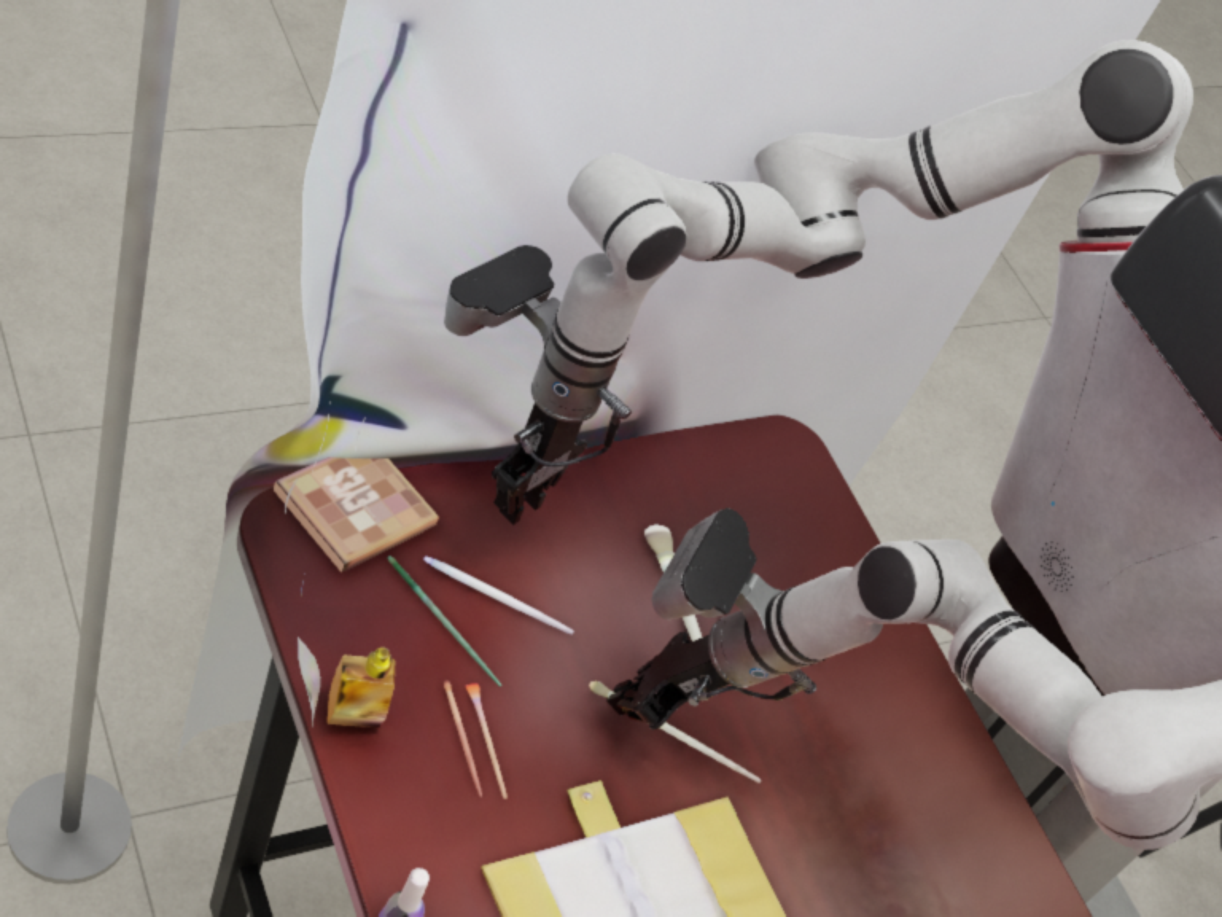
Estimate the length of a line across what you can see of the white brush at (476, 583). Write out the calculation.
True size ≈ 14.4 cm
Endpoints: (425, 558), (572, 632)
Apparent size = √((572 − 425)² + (632 − 558)²) = 165 px
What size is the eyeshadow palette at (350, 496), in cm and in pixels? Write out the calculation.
True size ≈ 10.5 cm
Endpoints: (320, 460), (392, 547)
Apparent size = √((392 − 320)² + (547 − 460)²) = 113 px
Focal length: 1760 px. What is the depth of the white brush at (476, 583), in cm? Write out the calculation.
Distance = focal length × true size / apparent size = 1760 × 14.4 / 165 = 153.6 cm
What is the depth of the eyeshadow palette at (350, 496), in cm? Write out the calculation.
Distance = focal length × true size / apparent size = 1760 × 10.5 / 113 = 163.5 cm
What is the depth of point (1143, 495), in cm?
122.9
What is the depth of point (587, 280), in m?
1.277
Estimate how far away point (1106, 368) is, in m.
1.247
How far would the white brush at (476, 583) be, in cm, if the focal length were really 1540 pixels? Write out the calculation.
Distance = focal length × true size / apparent size = 1540 × 14.4 / 165 = 134.4 cm
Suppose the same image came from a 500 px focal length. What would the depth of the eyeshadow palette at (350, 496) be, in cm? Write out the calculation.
Distance = focal length × true size / apparent size = 500 × 10.5 / 113 = 46.5 cm
